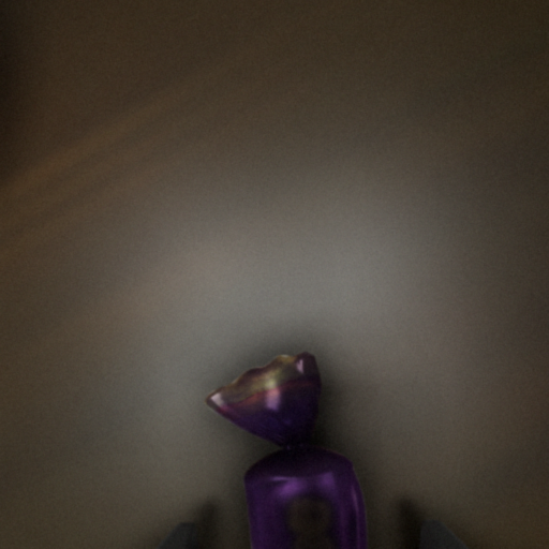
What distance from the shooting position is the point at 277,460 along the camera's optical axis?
0.118 m

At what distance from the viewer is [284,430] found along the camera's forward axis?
0.117 meters

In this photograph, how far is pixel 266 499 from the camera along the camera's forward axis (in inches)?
4.50

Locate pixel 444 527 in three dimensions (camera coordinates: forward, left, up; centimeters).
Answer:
(9.6, -2.7, -4.1)

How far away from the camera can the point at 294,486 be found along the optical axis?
4.49 inches

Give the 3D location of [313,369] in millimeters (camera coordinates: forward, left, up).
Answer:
(120, -8, -19)

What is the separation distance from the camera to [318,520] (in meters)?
0.113

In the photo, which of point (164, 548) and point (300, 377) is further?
point (300, 377)

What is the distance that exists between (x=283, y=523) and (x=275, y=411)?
2.1 centimetres

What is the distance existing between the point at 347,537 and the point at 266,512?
16mm

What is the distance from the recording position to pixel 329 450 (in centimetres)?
11.8

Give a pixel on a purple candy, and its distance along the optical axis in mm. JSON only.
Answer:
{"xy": [301, 484], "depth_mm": 114}

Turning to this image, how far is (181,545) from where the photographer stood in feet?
0.299

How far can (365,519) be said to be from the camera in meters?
0.115

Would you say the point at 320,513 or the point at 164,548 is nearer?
the point at 164,548
